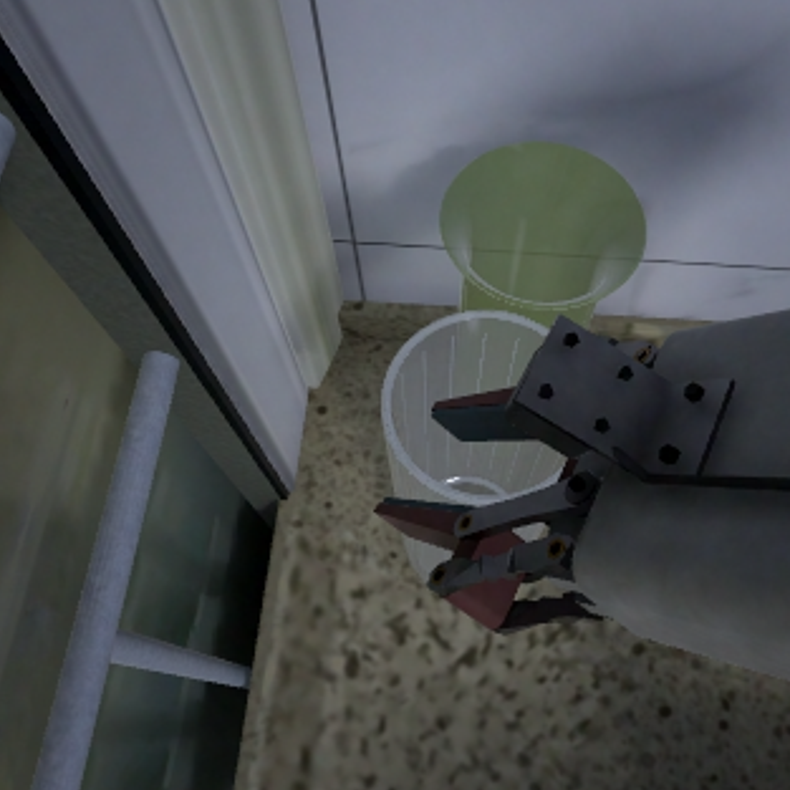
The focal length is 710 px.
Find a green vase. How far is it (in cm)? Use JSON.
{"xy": [501, 238], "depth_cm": 41.2}
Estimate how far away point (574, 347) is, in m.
0.177
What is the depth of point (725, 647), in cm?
15.6
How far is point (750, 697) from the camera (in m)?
0.481
